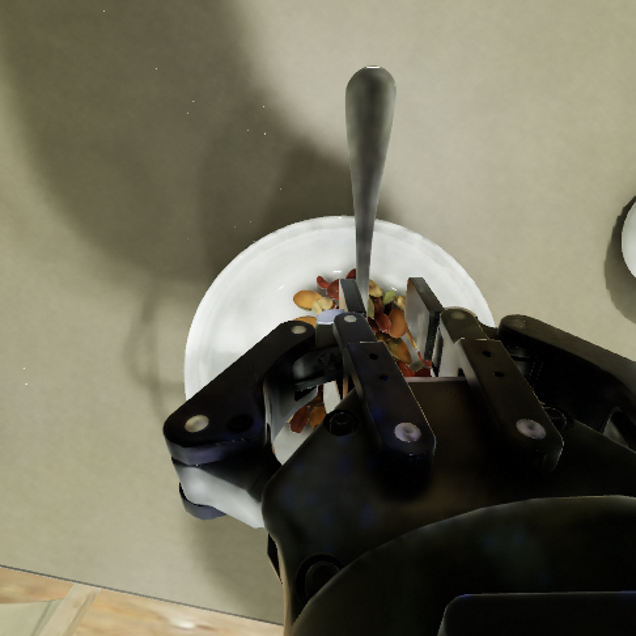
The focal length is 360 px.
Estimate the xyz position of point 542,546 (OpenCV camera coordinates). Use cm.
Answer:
(2.2, 2.2, 3.5)

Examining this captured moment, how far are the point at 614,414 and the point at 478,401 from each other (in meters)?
0.04

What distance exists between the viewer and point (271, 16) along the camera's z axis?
8.91 inches

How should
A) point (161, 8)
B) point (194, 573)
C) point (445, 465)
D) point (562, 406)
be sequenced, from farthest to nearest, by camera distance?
point (194, 573)
point (161, 8)
point (562, 406)
point (445, 465)

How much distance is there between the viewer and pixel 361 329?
0.12 m

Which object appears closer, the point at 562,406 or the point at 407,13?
the point at 562,406

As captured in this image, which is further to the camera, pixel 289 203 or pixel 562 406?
pixel 289 203

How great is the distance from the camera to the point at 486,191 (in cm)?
24.0

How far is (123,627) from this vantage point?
1.31 m

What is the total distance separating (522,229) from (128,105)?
272mm

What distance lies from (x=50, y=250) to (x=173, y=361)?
0.11 metres

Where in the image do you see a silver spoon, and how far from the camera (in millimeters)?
[373,135], 154 millimeters

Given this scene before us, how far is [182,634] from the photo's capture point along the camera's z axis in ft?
4.31

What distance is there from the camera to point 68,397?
25.6cm

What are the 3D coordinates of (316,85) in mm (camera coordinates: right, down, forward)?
(-1, -149, 231)

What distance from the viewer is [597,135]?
0.24 meters

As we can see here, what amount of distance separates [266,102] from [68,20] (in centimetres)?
13.2

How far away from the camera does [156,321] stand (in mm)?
249
